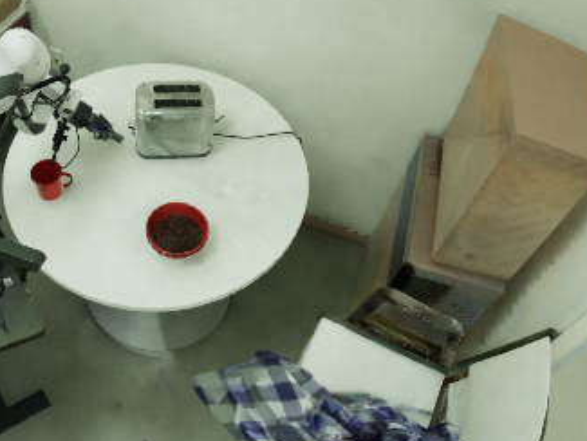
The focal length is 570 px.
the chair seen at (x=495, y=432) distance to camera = 1.30m
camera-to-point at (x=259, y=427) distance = 1.44m
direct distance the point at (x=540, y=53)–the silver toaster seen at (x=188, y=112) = 0.97m
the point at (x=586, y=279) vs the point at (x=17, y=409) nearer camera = The point at (x=586, y=279)
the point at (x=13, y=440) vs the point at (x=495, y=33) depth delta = 0.32m
